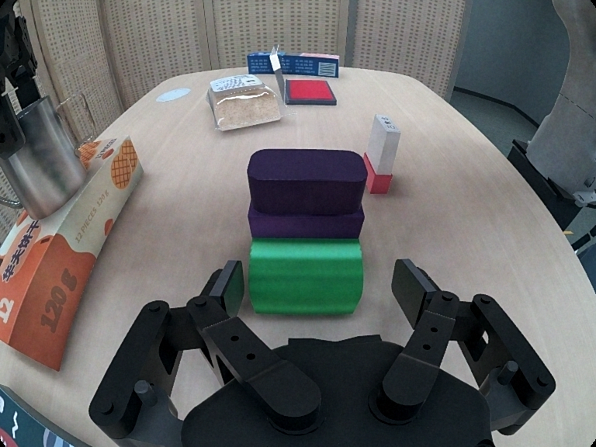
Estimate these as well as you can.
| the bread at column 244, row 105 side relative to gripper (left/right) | Left. |
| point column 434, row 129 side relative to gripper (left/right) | Right. |
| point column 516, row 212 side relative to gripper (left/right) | Right. |
